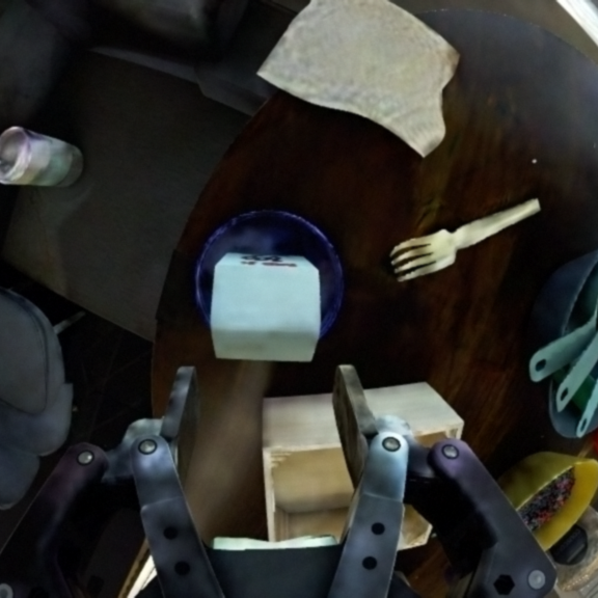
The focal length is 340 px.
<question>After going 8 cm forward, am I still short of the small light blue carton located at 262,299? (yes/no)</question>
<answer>no</answer>
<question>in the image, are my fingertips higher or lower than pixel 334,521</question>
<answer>higher</answer>
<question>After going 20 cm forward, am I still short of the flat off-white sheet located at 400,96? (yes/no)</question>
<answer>no</answer>
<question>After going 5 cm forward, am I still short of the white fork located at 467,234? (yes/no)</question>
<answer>yes</answer>
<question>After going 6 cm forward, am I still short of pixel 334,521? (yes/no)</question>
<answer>no</answer>
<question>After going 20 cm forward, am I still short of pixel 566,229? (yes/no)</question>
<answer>no</answer>
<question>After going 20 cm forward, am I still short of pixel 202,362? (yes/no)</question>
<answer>no</answer>
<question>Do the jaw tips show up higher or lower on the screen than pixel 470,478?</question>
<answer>higher</answer>
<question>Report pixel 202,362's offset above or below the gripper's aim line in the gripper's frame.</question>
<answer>down by 5.9 cm</answer>
